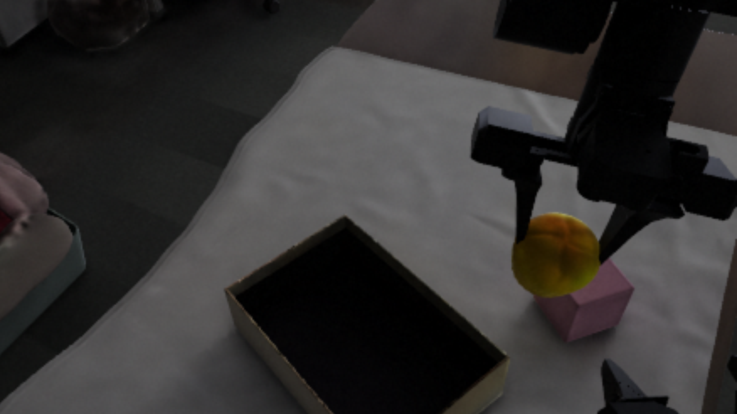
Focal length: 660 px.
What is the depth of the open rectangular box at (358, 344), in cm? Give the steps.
True span: about 16.9 cm
Edge pixels: (294, 398), (429, 286)
Span in pixels = sqrt((429 - 294)^2 + (398 - 286)^2) = 175 px
Distance from the camera = focal length * true span / span in pixels = 660 * 16.9 / 175 = 63.7 cm
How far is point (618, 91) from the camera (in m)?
0.443
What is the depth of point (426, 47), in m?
1.027
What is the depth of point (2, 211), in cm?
167.5
